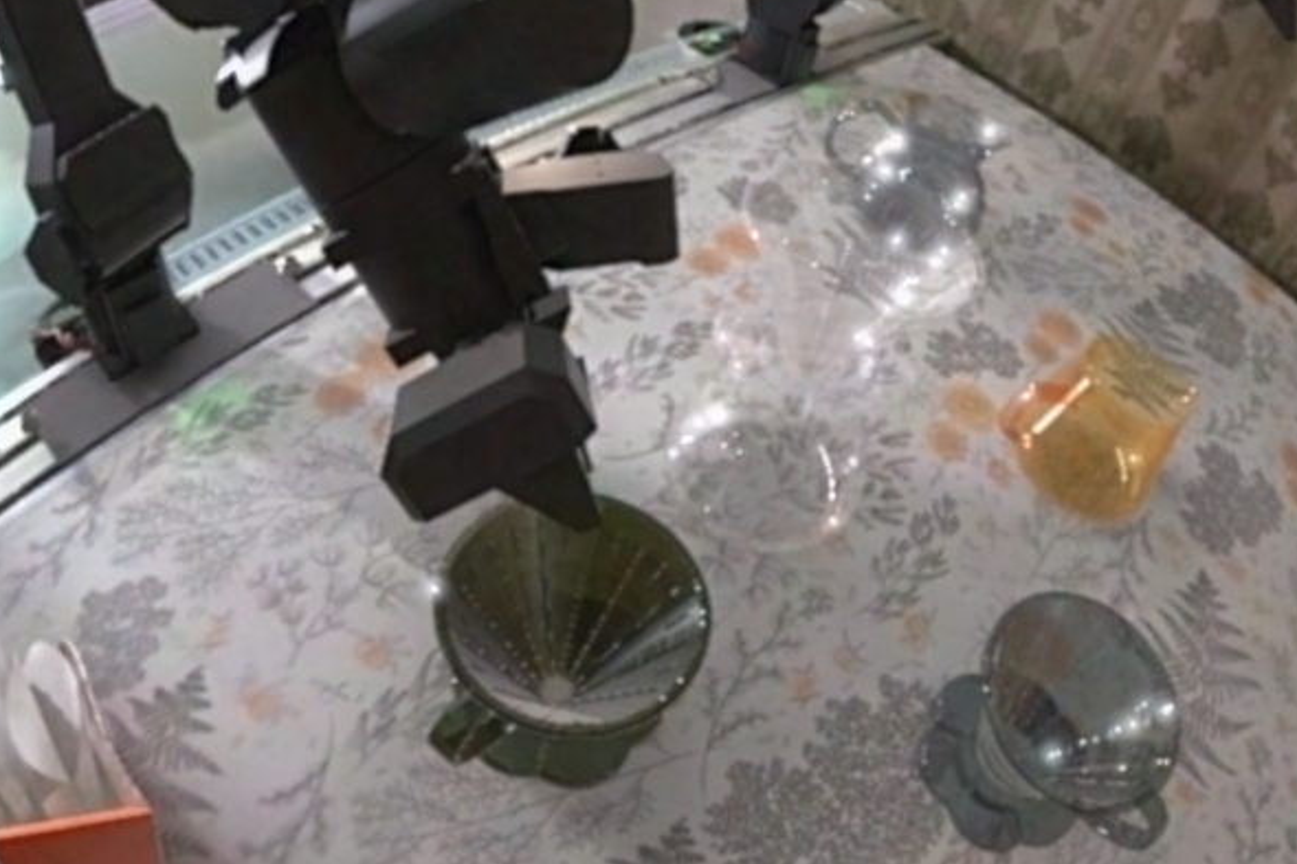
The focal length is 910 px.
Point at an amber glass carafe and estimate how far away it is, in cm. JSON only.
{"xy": [1117, 425], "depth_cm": 46.7}
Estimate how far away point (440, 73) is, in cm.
20.4
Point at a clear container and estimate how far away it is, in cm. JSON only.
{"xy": [834, 344], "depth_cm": 36.6}
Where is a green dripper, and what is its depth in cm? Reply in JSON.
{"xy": [530, 601], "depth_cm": 38.6}
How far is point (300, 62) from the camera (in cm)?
23.0
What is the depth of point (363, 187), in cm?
26.0
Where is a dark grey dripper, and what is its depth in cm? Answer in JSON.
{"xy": [1040, 711], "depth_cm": 41.6}
